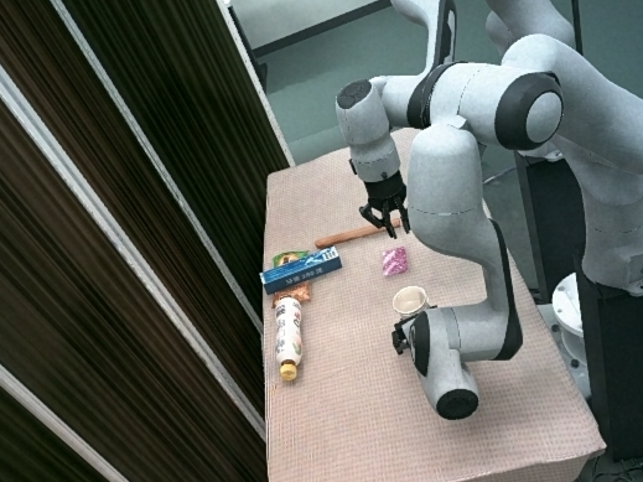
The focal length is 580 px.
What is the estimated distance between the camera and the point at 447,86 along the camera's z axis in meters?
0.85

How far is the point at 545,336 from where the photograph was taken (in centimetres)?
118.3

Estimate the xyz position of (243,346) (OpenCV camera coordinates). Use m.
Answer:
(-0.275, 0.369, 2.053)

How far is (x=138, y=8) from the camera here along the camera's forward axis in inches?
67.49

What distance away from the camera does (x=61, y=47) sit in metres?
1.47

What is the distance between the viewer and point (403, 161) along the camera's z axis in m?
1.81

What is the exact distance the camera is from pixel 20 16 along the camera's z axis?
1.31 metres

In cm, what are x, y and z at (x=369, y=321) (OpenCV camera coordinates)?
(11.3, 18.8, 137.3)

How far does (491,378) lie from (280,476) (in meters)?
0.46

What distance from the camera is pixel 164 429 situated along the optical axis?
1319 millimetres

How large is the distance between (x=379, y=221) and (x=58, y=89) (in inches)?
32.61

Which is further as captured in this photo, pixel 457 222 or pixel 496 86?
pixel 457 222

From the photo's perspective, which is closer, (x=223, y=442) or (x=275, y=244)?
(x=223, y=442)

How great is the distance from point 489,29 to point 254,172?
3.369 feet

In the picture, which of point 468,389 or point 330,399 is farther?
point 330,399

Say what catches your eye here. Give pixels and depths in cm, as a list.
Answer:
- blue long box (297, 270): 151.2 cm
- brown wooden rod (359, 233): 159.2 cm
- dark pole (575, 27): 215.8 cm
- white bottle (288, 330): 136.0 cm
- magenta cards (398, 262): 147.5 cm
- paper cup (406, 297): 126.3 cm

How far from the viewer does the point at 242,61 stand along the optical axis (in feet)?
6.78

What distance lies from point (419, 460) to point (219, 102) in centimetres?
139.0
